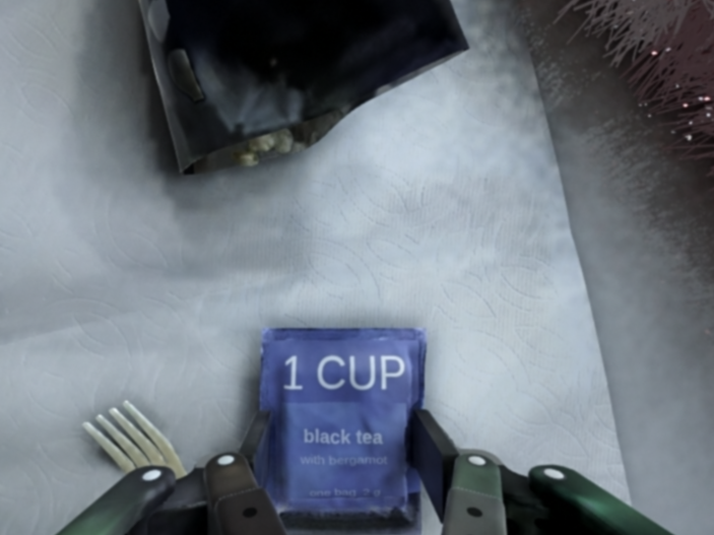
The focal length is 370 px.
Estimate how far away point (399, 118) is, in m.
0.161
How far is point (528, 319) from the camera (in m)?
0.158
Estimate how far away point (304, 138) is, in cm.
15.6
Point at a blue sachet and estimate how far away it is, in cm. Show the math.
Position in the image: (324, 449)
Opposite edges: (341, 534), (343, 328)
Span in pixels = √((343 - 341)² + (534 - 328)²) = 206 px
Actual span ≈ 8.2 cm
Depth = focal length · actual span / span in pixels = 370 · 8.2 / 206 = 14.7 cm
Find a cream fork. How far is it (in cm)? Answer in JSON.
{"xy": [150, 450], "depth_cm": 15.8}
